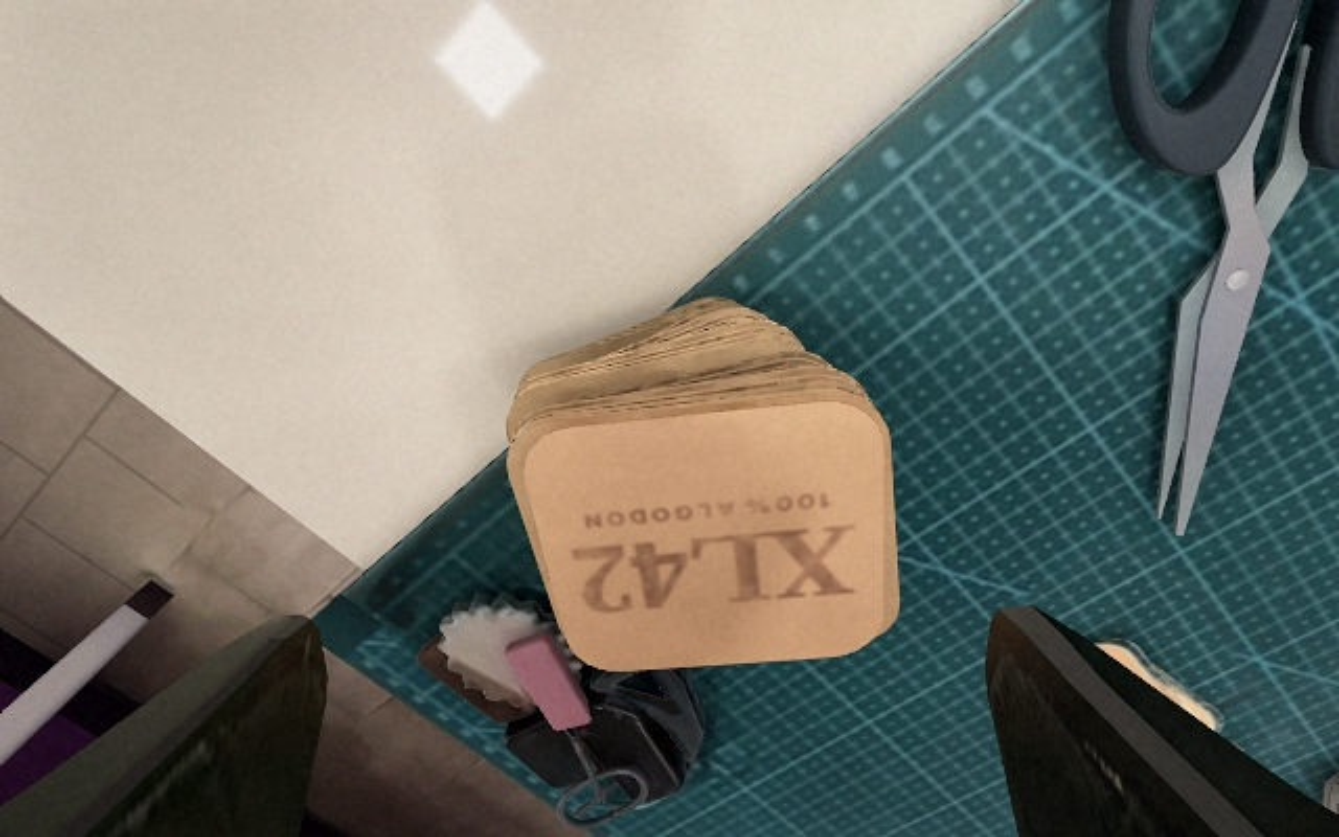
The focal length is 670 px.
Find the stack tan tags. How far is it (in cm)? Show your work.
Position in the image: (609, 503)
Opposite edges: (544, 557), (882, 522)
Span in pixels = √((882 − 544)² + (557 − 522)²) = 340 px
Actual span ≈ 5.9 cm
Distance from the camera = focal length × actual span ÷ span in pixels = 670 × 5.9 ÷ 340 = 11.6 cm
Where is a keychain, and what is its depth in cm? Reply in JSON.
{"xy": [507, 655], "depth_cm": 18.7}
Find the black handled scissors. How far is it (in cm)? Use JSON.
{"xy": [1216, 302], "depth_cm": 14.6}
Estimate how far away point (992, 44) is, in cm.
13.2
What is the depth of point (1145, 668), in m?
0.193
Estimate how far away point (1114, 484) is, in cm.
17.3
